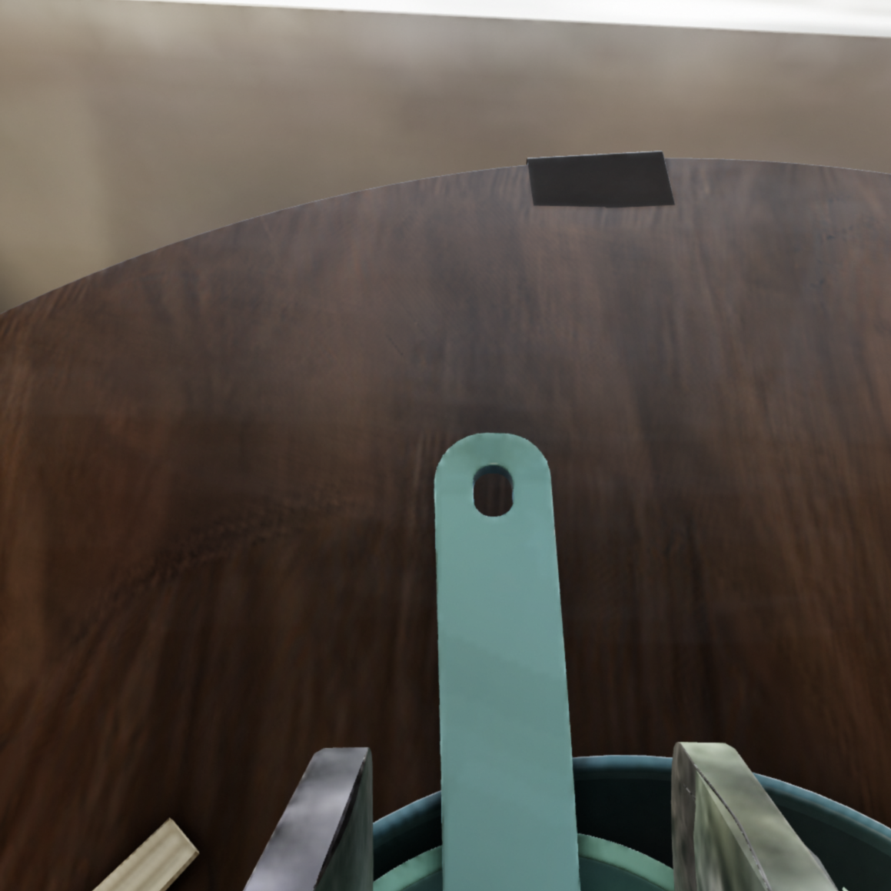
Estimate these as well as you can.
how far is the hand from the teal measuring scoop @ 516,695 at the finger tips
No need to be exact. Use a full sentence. The teal measuring scoop @ 516,695 lies roughly 5 cm from the fingertips.
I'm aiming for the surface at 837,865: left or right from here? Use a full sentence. From the hand's current position, the surface at 837,865 is to the right.
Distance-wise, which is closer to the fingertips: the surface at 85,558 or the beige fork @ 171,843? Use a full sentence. The hand is nearer to either the surface at 85,558 or the beige fork @ 171,843, and that one is the beige fork @ 171,843.
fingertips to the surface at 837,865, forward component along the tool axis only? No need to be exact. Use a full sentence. Only counting the approach direction, the surface at 837,865 is forward of the fingertip plane by 5 cm.
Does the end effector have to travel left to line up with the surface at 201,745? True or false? True.
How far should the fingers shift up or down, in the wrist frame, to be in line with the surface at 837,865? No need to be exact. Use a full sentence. To line the gripper up with the surface at 837,865 in its own frame, it must move 3 cm down.
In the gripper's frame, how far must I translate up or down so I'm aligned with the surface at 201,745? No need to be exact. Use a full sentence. The up/down offset of the surface at 201,745 from the tool axis, in the gripper's frame, is 4 cm down.
